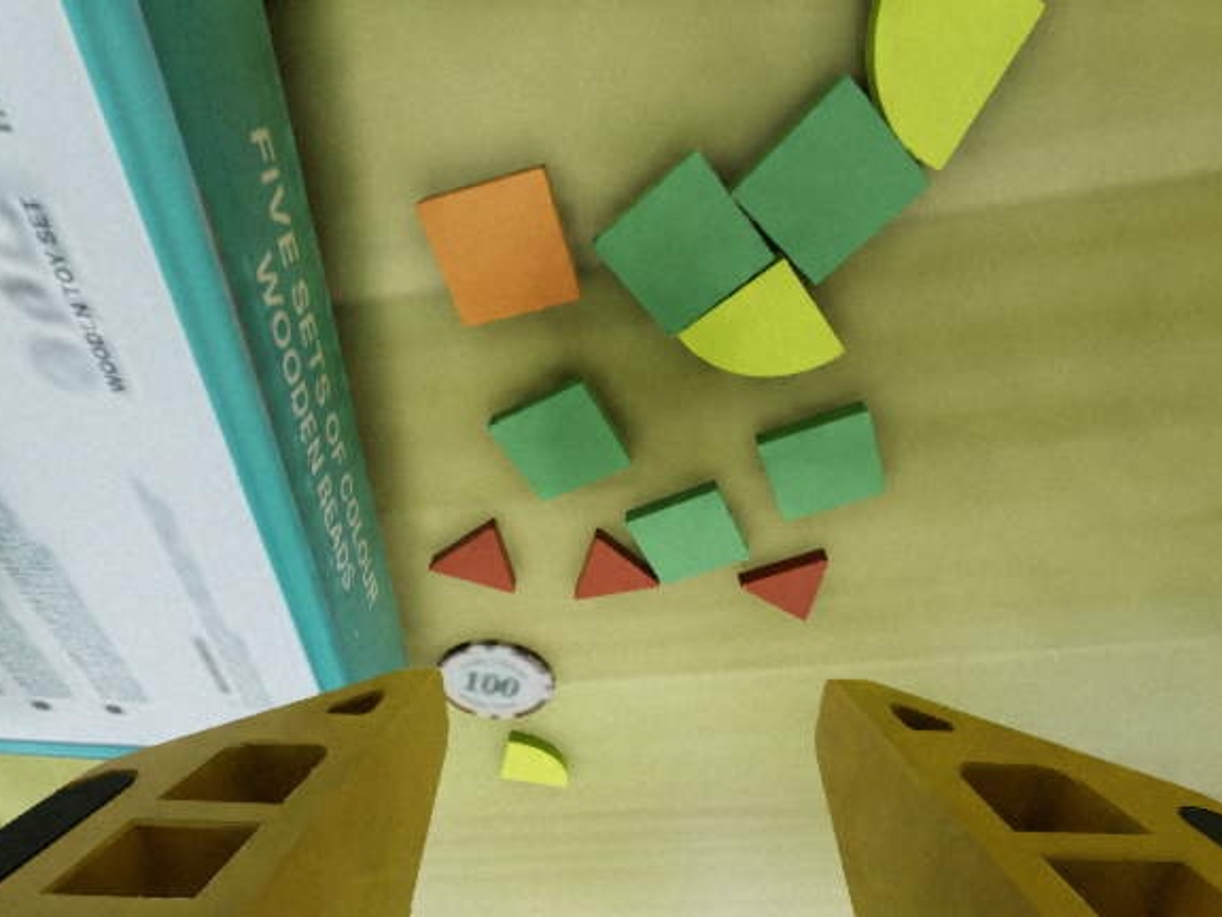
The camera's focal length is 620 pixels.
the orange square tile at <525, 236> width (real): 0.026 m
